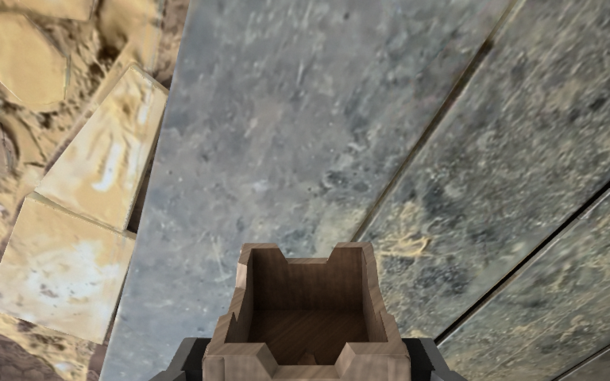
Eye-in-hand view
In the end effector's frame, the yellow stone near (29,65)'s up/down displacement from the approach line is 136 millimeters up.
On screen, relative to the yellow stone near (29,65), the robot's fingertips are lower.
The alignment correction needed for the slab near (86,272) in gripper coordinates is 301 millimeters left and 124 millimeters down.
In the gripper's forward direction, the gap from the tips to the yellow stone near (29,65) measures 236 millimeters.
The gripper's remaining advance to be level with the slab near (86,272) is 277 millimeters.
